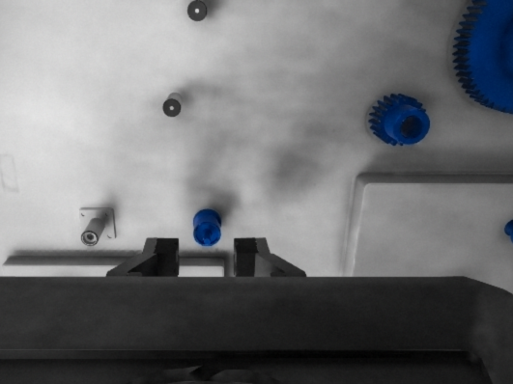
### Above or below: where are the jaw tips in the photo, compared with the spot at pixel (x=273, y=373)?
Above

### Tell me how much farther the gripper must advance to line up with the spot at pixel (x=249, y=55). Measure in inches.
~0.9 in

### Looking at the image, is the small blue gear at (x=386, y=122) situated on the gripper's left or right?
Right

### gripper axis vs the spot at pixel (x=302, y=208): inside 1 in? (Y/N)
N

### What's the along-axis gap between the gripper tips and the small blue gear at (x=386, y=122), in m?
~0.009 m

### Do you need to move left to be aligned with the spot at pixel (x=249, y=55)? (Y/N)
N

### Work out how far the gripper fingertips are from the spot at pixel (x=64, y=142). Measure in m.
~0.086 m

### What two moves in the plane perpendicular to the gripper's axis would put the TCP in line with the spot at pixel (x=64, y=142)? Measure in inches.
2.7 in to the left, then 1.8 in up

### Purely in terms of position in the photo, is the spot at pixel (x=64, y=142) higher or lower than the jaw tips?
Higher

